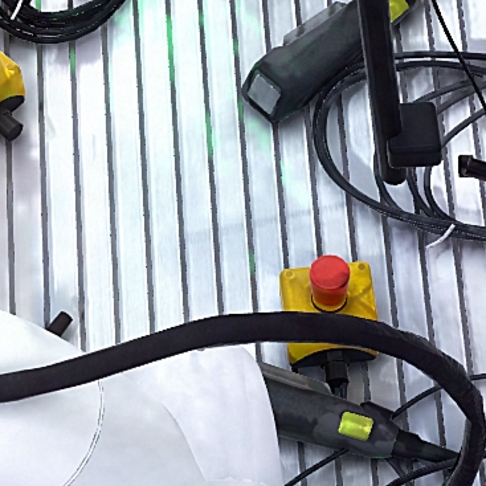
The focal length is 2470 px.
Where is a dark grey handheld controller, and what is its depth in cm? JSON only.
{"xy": [305, 70], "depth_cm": 221.3}
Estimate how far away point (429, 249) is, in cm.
217.5
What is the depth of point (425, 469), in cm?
205.0
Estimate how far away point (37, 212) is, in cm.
219.1
